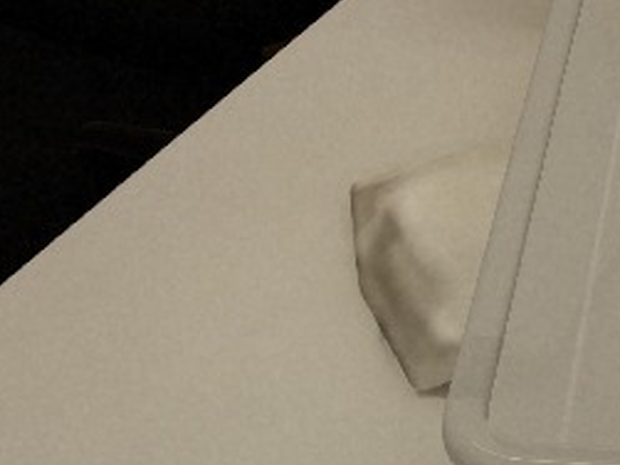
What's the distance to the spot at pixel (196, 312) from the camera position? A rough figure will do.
About 52 centimeters

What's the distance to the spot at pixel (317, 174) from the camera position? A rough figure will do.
About 58 centimeters

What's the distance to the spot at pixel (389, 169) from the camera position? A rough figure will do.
About 58 centimeters

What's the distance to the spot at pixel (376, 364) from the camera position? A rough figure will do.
About 49 centimeters

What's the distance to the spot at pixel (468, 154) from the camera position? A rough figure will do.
About 57 centimeters

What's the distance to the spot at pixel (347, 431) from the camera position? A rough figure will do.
About 46 centimeters

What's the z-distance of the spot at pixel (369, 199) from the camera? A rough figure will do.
About 55 centimeters

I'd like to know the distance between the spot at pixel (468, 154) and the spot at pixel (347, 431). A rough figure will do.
About 14 centimeters

